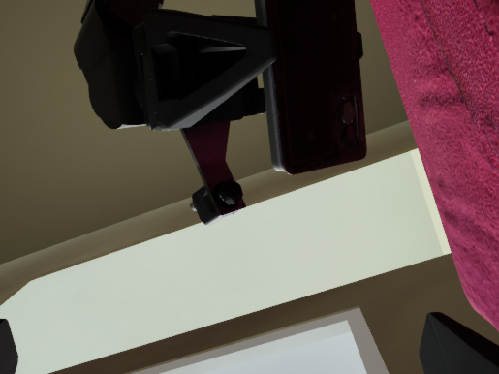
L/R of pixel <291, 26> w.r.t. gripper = right
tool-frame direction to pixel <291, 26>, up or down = up
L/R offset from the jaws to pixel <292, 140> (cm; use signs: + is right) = +3.7
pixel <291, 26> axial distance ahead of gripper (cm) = 14.7
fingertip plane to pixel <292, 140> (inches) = 4.9
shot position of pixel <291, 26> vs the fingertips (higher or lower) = higher
